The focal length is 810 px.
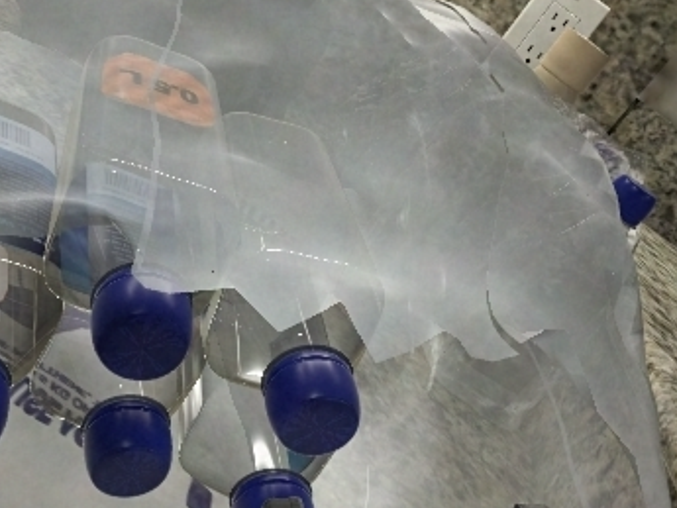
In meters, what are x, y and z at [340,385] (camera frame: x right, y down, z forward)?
(0.000, 0.042, 0.258)

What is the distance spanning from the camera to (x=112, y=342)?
0.762 feet

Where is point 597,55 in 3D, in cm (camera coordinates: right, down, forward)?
(18.8, -14.4, 61.1)

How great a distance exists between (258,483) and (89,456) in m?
0.063

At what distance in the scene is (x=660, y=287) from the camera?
0.668m

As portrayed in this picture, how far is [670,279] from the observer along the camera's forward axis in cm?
72.9

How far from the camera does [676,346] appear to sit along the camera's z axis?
529 millimetres

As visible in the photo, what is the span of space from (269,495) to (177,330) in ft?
0.286

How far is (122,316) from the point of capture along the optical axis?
229mm

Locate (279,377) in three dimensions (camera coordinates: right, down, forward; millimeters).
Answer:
(-19, 40, 262)

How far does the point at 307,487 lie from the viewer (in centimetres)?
30.4

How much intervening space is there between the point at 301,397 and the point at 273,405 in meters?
0.011

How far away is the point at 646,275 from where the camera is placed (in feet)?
2.210

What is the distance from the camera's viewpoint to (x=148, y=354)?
0.778 feet

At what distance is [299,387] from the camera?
0.255 metres
